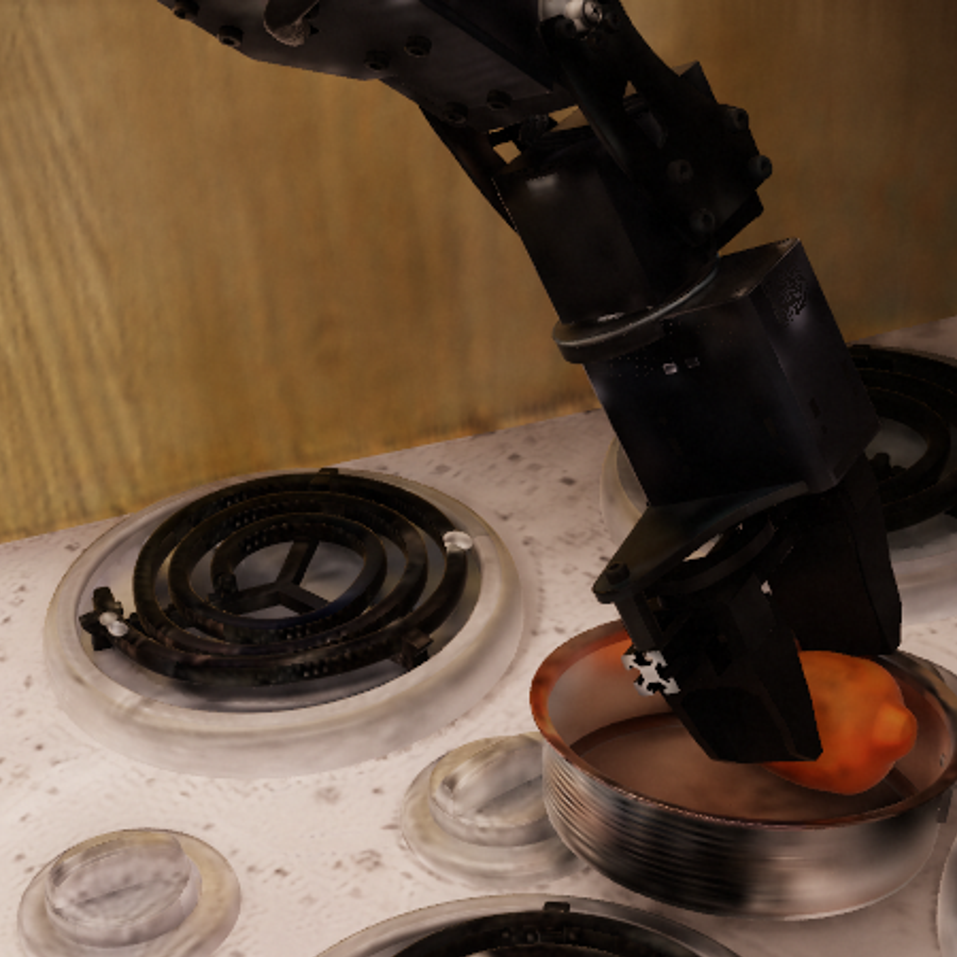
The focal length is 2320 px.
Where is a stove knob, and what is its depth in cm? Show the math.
Location: (141, 890)
Opposite edges: (46, 903), (193, 874)
Size in the image = sqrt((193 - 46)^2 + (903 - 874)^2) = 150 px
Actual size: about 3.5 cm
Depth = focal length * actual size / size in the image = 2320 * 3.5 / 150 = 54.1 cm
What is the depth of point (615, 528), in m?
0.655
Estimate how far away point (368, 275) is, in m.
0.681
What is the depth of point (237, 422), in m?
0.698
